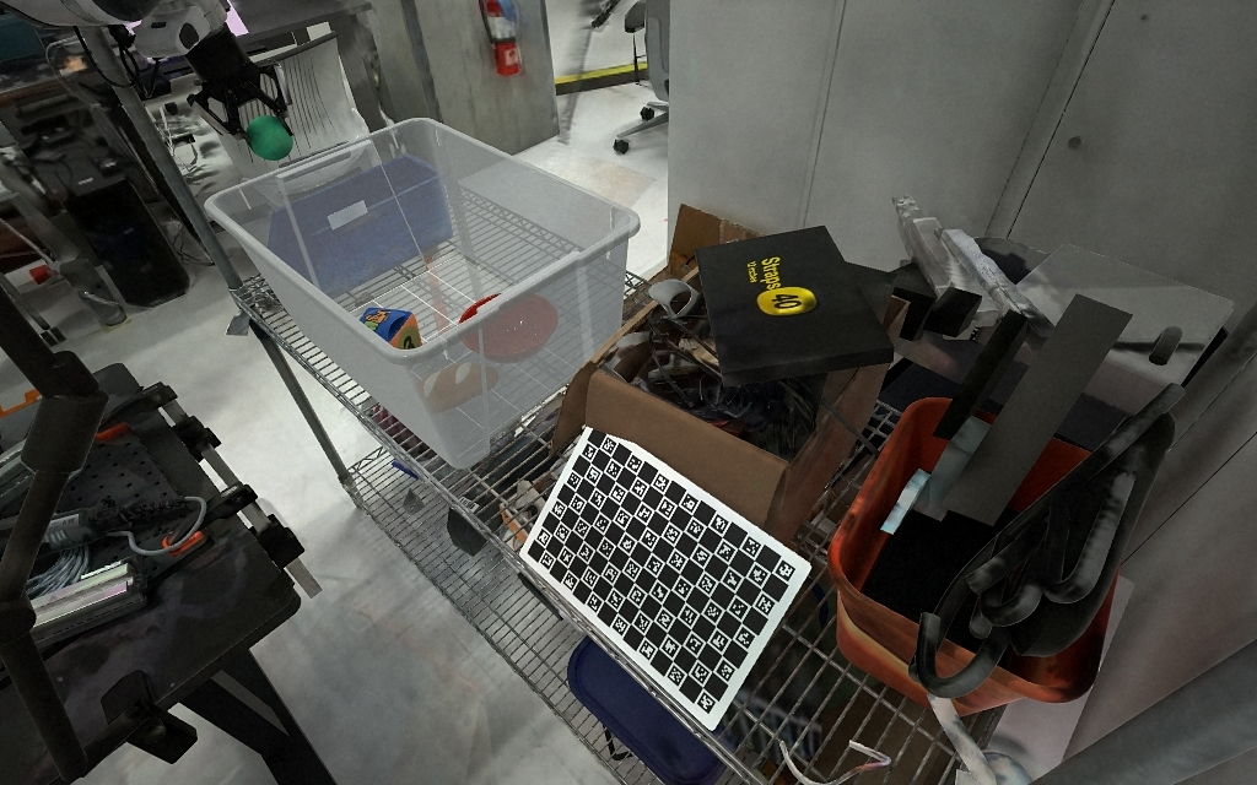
Compared to 10 centimetres, is the checkerboard patterned board near column 694, row 573 wider? Answer in JSON.
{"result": true}

Give me the range from the camera to the green ball near column 273, row 141. (in centimetres) Answer in JSON.
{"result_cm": 100.4}

Quick question, how long is the checkerboard patterned board near column 694, row 573, in centimetres? Answer in JSON.
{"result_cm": 29.7}

For the flat black box near column 808, row 319 and the clear plastic bin near column 556, row 237, which is farther from the camera? Answer in JSON.
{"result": "clear plastic bin"}

